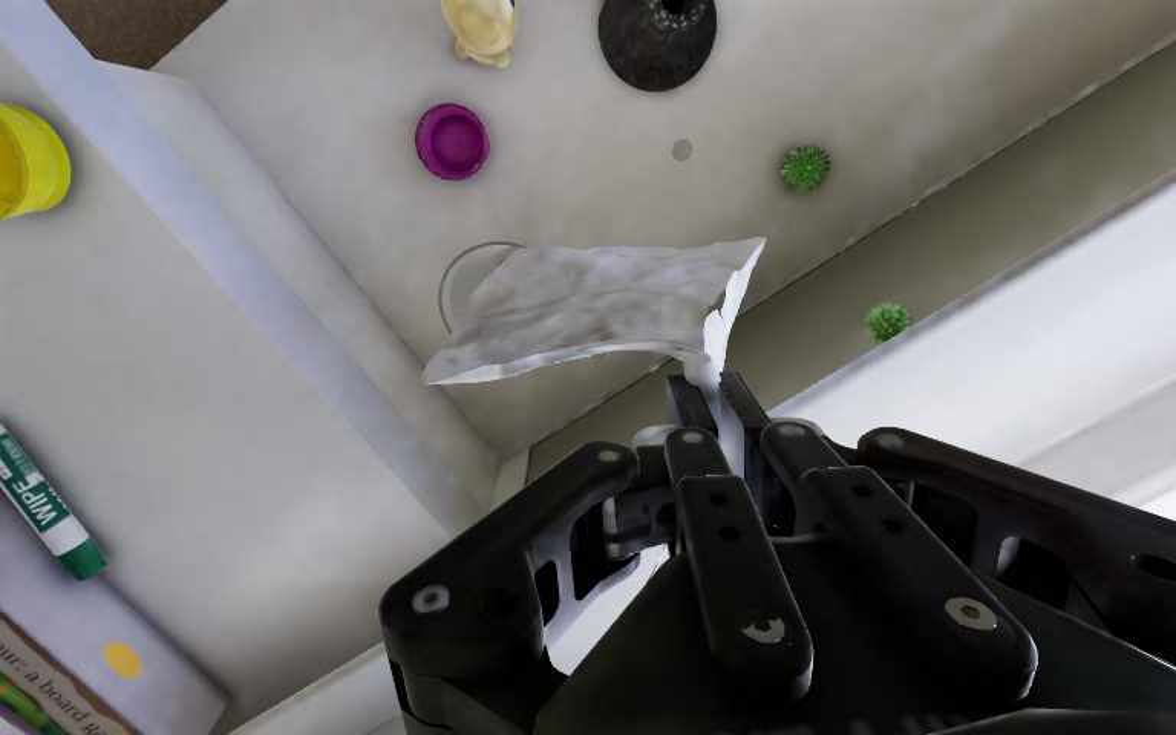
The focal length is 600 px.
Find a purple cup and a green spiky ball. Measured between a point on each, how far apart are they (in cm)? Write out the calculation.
Purple cup: at (463, 140), depth ≈ 50.7 cm
Green spiky ball: at (810, 176), depth ≈ 49.4 cm
Gap across the image ≈ 29.3 cm
Depth gap = 50.7 - 49.4 = 1.3 cm
Straight-line distance = √(gap across the image² + depth gap²) = √(29.3² + 1.3²) = 29.3 cm
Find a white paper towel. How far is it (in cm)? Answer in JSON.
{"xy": [630, 303], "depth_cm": 21.5}
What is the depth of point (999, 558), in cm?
10.6
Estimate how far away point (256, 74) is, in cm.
49.2
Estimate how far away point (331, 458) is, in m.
0.371
